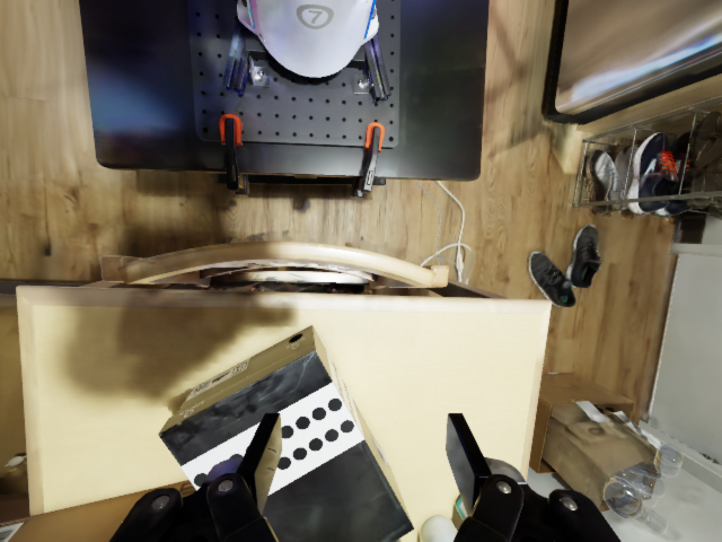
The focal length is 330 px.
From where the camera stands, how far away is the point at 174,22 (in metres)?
0.459

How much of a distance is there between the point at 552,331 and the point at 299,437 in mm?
1519

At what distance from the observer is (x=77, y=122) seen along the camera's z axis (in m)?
1.108

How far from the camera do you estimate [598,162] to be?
1416 millimetres

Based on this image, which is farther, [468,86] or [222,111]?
[468,86]

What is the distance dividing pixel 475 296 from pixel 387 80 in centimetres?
52.2

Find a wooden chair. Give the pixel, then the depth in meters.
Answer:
[169,271], 0.417 meters

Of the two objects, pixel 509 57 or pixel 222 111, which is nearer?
pixel 222 111

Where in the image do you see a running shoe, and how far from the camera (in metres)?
[645, 177], 1.230 metres

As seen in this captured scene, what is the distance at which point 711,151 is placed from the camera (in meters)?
1.035

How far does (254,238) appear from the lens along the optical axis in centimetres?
126.6

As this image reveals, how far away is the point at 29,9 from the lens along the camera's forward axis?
104.3 centimetres

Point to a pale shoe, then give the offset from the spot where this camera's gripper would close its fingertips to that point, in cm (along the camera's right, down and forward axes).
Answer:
[610, 185], offset (106.9, -43.9, 123.0)

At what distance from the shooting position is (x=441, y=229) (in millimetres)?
1405

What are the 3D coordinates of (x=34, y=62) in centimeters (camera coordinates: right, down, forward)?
(-106.6, -67.9, 106.4)

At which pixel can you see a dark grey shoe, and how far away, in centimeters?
(584, 244), 148.5 centimeters

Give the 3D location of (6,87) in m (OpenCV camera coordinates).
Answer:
(-1.153, -0.596, 1.059)

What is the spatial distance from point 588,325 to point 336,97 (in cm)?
170.0

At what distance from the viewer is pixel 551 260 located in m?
1.527

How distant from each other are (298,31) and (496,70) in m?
1.295

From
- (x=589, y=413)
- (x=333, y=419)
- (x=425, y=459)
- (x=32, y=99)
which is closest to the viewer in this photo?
(x=333, y=419)
